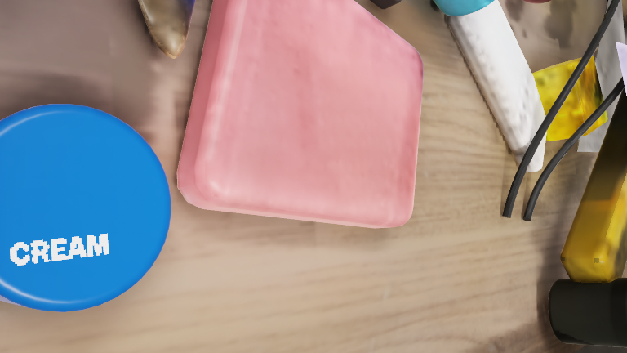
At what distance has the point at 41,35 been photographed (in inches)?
7.09

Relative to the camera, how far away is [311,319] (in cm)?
24.7

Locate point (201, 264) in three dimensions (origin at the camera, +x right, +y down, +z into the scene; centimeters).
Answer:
(-4.6, 3.6, 21.1)

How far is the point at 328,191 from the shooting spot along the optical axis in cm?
22.9

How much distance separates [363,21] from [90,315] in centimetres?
18.0

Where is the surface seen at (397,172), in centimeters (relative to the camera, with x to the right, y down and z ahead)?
(4.2, -0.2, 26.4)

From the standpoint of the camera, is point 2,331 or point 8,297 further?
point 2,331

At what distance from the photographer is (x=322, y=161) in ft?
0.751

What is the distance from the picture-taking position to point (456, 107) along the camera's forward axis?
357 millimetres

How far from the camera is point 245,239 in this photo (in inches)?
8.95

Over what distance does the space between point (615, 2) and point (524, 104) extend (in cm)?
12.4

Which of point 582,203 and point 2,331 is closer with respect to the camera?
point 2,331

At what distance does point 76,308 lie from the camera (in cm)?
14.6

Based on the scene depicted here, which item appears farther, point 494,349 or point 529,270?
point 529,270

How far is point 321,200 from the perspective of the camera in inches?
8.89

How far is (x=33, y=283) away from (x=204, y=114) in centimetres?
8.6

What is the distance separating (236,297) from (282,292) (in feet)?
0.082
